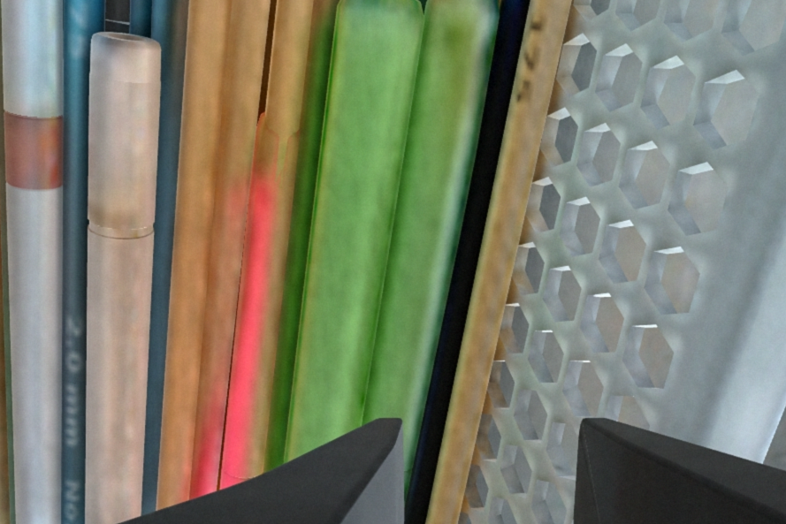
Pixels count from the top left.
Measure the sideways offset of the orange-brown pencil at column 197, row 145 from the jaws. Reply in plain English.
5.1 cm to the left, roughly.
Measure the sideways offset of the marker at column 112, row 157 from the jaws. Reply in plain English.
6.4 cm to the left, roughly.
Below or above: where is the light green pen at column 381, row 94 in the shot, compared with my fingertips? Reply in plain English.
The light green pen at column 381, row 94 appears above the fingertips in the shot.
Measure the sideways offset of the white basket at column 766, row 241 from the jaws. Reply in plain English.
4.0 cm to the right, roughly.
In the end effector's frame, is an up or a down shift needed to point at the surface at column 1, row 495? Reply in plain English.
Shift down.
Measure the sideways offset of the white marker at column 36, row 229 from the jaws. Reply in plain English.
8.1 cm to the left, roughly.
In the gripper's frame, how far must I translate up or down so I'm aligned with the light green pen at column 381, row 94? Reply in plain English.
You'd move 3.4 cm up.
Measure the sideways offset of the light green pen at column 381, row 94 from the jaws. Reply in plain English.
1.6 cm to the left, roughly.
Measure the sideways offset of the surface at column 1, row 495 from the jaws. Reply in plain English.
10.4 cm to the left, roughly.
